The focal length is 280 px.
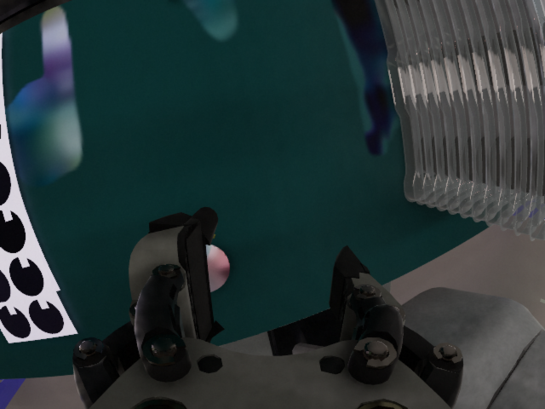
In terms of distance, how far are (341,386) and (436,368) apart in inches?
1.15

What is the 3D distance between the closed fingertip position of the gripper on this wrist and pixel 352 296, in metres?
0.061

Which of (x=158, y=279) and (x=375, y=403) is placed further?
(x=158, y=279)

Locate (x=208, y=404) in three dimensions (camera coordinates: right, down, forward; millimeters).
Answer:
(-12, 37, 42)

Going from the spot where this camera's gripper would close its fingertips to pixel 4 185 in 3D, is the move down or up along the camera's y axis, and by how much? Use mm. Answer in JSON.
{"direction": "up", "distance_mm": 44}

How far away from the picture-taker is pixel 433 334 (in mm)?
253

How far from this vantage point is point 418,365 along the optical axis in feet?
0.206

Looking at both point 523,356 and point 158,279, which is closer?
point 158,279

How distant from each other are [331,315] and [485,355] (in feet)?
1.842

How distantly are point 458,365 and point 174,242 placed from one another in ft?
0.308

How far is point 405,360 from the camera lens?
71mm

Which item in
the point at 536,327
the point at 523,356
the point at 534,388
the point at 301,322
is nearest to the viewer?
the point at 534,388

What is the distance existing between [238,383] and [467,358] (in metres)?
0.271

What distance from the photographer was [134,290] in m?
0.085

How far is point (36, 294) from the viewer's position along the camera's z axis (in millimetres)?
178

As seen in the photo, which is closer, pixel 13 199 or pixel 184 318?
pixel 184 318

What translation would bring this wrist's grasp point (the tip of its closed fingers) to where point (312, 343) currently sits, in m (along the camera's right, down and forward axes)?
(0.099, 0.318, 0.501)

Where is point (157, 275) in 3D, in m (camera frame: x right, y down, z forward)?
(-0.032, 0.020, 0.072)

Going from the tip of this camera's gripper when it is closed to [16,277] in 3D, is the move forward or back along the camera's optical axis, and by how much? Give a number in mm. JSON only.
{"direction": "forward", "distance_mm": 32}

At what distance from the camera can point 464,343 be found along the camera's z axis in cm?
21.4

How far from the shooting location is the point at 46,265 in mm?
180

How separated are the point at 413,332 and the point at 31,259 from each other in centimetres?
26.6

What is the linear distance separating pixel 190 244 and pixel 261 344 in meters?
0.726

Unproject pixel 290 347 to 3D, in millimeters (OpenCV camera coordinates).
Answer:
(65, 507, 914)

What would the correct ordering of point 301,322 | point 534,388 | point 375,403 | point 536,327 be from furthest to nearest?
point 301,322 > point 536,327 > point 534,388 > point 375,403

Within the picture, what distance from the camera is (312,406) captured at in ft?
0.138

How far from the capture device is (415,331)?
0.274m
